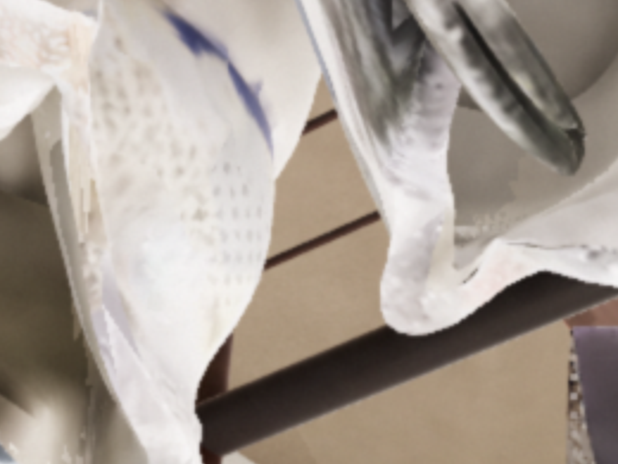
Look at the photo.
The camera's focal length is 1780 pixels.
depth at the surface at (58,372) (cm) = 27
depth to the surface at (612,110) (cm) = 27
distance camera to the surface at (120,377) (cm) = 24
distance camera to the surface at (60,441) (cm) = 27
